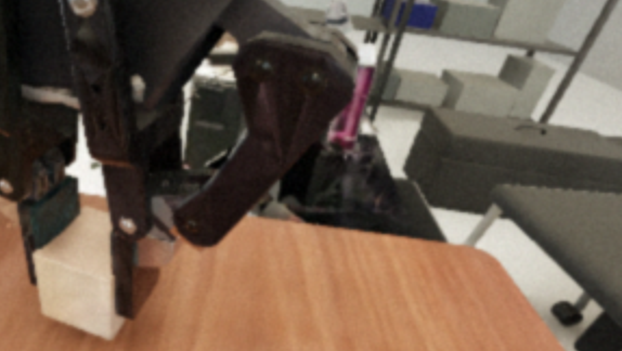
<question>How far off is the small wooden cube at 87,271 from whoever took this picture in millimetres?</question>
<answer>110</answer>
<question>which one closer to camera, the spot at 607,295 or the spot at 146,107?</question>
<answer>spot at 146,107</answer>
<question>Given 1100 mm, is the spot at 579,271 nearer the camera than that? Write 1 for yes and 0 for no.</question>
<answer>1</answer>
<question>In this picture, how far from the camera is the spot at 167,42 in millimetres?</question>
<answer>78</answer>
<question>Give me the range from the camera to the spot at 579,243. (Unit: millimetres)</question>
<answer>886</answer>
